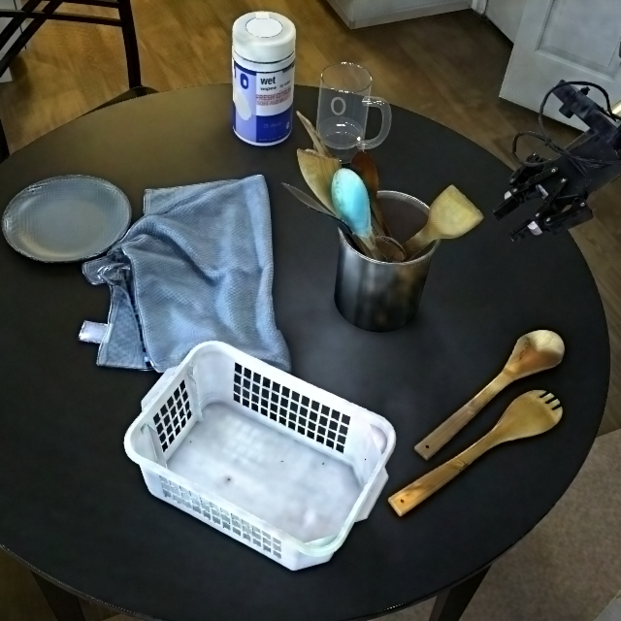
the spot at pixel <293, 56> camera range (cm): 134.3
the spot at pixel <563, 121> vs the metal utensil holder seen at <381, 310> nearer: metal utensil holder seen at <381, 310>
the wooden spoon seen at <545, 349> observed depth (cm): 117.4
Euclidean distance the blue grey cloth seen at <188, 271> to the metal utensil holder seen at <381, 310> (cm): 31.0
